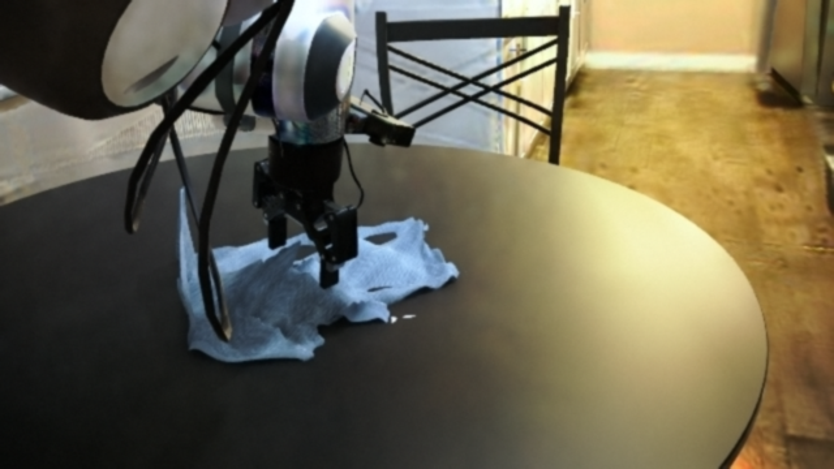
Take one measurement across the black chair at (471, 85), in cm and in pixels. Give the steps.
Physical size ~ 42.6 cm
Opposite edges: (379, 85), (565, 85)
Size in the image = 565 - 379 = 186 px
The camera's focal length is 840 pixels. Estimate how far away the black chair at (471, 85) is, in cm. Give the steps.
Depth = focal length * physical size / size in the image = 840 * 42.6 / 186 = 192.4 cm
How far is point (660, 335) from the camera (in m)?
0.839
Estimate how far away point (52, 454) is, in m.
0.700
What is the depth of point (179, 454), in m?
0.694
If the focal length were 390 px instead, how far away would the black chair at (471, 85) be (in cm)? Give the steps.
Depth = focal length * physical size / size in the image = 390 * 42.6 / 186 = 89.3 cm
